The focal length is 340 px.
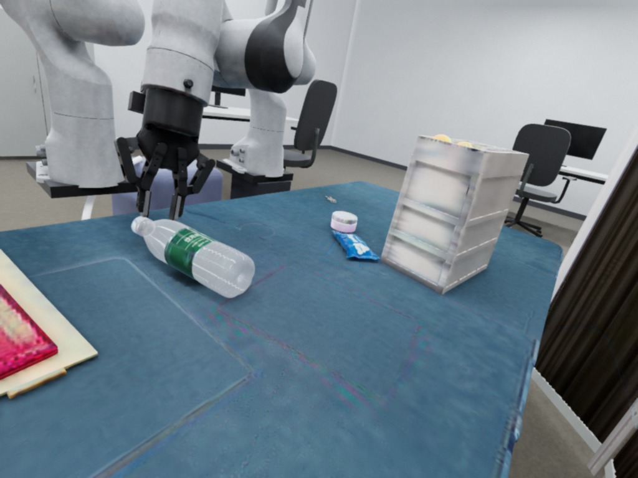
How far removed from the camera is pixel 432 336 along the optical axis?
1.518 ft

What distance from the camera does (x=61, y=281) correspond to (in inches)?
17.13

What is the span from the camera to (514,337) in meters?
0.497

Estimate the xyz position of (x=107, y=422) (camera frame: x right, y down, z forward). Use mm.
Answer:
(-173, 150, 276)

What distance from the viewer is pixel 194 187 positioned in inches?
19.95

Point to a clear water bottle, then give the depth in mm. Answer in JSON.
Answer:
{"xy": [227, 267], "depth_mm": 431}

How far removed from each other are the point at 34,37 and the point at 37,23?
0.080 ft

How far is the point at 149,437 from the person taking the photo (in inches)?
10.64

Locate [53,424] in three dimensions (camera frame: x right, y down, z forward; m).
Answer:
(-0.210, 0.147, 0.267)

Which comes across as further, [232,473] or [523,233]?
[523,233]

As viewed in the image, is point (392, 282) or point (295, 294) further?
point (392, 282)

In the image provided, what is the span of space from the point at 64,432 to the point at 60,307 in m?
0.178

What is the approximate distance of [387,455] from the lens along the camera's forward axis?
0.955ft

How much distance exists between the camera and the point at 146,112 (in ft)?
1.480

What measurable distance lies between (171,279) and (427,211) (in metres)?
0.419

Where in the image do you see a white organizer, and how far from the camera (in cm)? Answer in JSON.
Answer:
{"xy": [478, 188], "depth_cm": 50.8}

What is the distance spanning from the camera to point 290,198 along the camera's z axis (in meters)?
0.953

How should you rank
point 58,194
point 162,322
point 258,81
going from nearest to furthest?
1. point 162,322
2. point 258,81
3. point 58,194

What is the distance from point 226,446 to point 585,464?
1.447 m

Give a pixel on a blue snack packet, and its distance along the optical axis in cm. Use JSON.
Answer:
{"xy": [352, 241], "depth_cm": 68.5}
